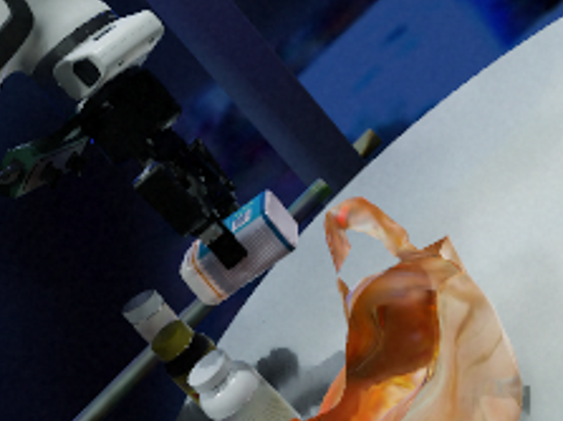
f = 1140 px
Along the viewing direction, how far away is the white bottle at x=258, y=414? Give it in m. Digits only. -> 0.945
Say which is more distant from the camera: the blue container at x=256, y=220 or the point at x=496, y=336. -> blue container at x=256, y=220
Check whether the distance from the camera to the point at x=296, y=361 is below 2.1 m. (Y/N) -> Y
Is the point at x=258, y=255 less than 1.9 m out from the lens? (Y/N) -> Y
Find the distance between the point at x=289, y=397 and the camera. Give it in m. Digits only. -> 1.032
